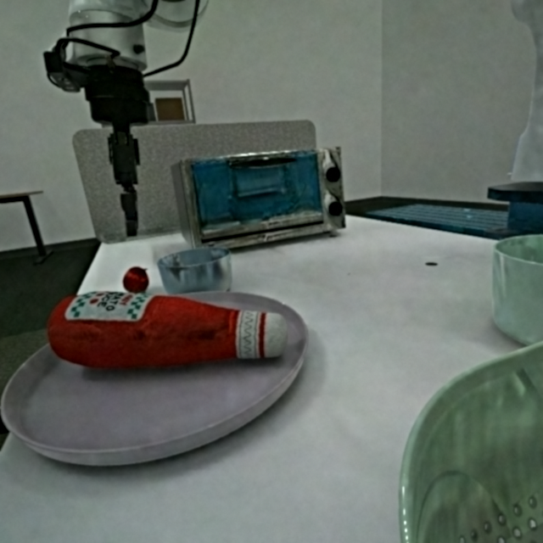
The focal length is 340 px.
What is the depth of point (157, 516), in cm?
18.7
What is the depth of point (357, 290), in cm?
47.7
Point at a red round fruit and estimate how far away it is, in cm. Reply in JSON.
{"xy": [137, 276], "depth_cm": 52.9}
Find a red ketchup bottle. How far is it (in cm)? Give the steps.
Location: (124, 330)
Opposite edges: (47, 329), (287, 329)
Size in pixels = 287 - 47 = 240 px
Real size ~ 21.2 cm
Distance from the camera = focal length * real size / size in pixels = 340 * 21.2 / 240 = 30.0 cm
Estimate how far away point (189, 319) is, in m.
0.299
